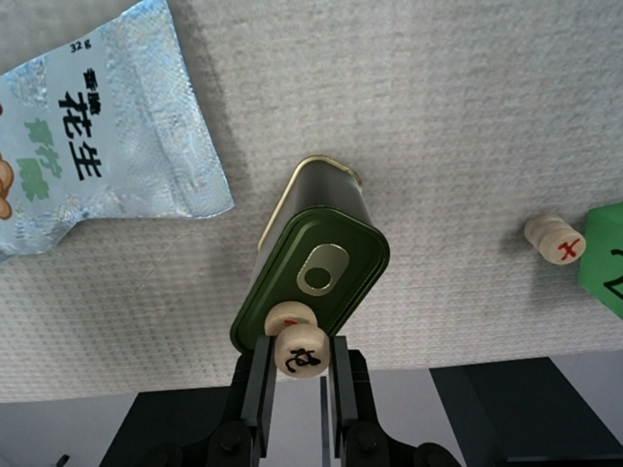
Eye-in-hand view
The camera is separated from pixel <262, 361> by 12 centimetres.
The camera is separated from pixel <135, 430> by 43 centimetres.
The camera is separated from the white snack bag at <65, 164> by 17 centimetres.
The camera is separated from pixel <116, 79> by 16 centimetres.
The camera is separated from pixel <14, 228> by 19 centimetres.
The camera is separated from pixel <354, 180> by 20 centimetres.
